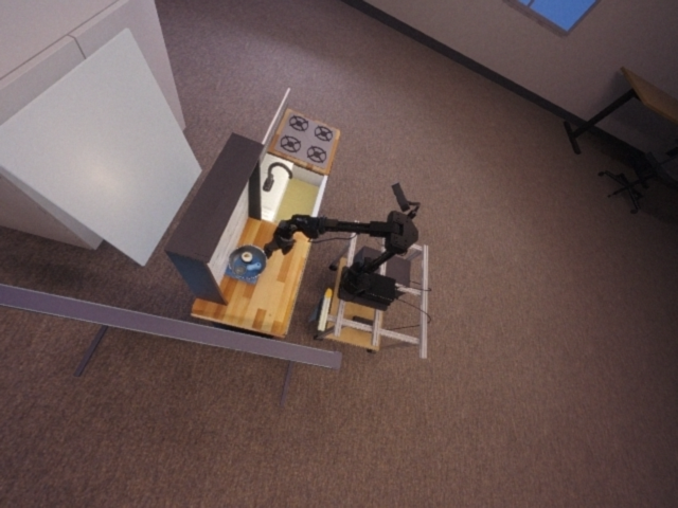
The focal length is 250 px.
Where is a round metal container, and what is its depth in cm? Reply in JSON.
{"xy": [248, 249], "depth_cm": 85.3}
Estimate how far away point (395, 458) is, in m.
1.233
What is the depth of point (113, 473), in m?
0.927
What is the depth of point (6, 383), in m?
0.935
